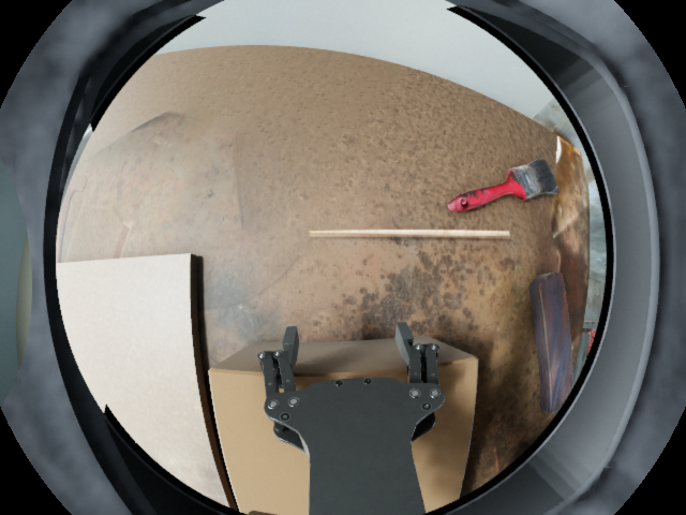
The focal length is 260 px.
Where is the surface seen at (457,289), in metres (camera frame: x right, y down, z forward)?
(0.135, 0.037, 0.282)

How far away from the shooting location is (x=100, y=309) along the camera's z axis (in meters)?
0.24

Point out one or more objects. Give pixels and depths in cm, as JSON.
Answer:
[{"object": "dark brown block", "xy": [546, 320], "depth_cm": 25.8}, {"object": "red handled paint brush", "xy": [520, 177], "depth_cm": 29.3}]

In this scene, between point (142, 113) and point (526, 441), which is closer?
point (526, 441)

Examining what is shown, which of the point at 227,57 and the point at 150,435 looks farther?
the point at 227,57

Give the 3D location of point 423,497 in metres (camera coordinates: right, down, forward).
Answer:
(0.067, 0.199, 0.141)

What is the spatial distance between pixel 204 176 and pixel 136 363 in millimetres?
260

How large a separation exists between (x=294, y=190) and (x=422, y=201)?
0.504ft

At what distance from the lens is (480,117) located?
32.0 cm

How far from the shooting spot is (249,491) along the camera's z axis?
0.449 feet

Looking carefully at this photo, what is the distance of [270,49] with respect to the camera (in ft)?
1.07

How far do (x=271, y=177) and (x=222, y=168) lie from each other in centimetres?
7.1

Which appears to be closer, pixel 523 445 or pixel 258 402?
pixel 258 402

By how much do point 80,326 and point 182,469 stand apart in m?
0.26

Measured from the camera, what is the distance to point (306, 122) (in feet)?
1.00

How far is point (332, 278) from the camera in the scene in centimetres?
27.9

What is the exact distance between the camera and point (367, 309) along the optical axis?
0.904 feet

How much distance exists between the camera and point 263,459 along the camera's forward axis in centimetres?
14.3
